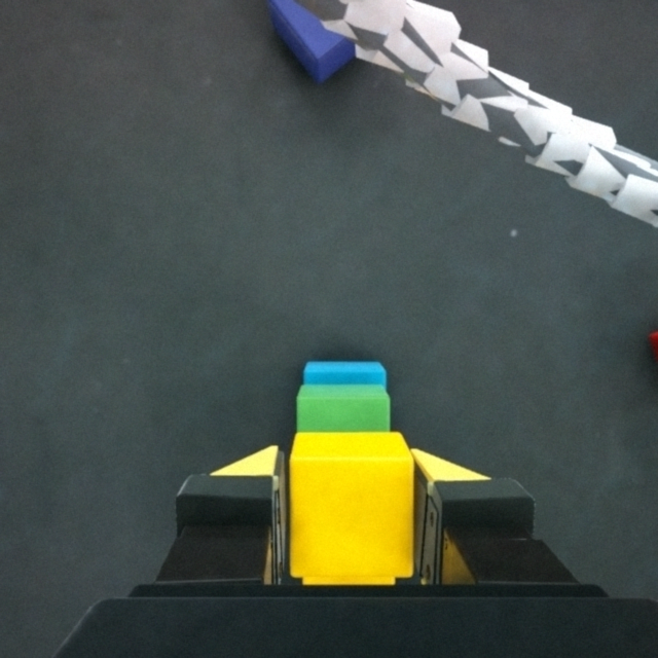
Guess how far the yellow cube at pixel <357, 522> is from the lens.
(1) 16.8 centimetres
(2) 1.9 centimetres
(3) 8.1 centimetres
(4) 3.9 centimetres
1
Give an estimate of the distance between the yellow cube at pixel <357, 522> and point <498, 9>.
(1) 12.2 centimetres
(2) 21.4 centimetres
2
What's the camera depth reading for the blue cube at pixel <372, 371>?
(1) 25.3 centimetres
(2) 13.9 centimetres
1
